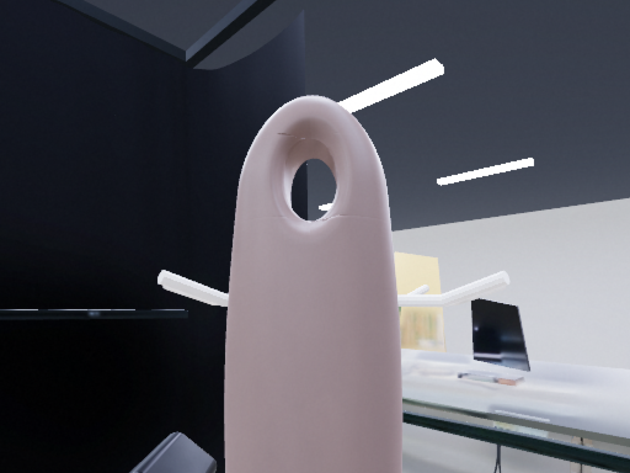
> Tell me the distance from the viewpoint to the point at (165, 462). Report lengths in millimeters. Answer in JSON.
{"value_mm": 115}
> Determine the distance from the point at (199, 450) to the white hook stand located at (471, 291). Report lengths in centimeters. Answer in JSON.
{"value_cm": 11.6}
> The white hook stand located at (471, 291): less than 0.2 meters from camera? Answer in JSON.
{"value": true}
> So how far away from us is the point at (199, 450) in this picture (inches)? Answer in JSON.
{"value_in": 5.4}
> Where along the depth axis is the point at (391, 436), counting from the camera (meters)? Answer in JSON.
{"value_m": 0.044}
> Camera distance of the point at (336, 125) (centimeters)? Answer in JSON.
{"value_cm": 5.7}
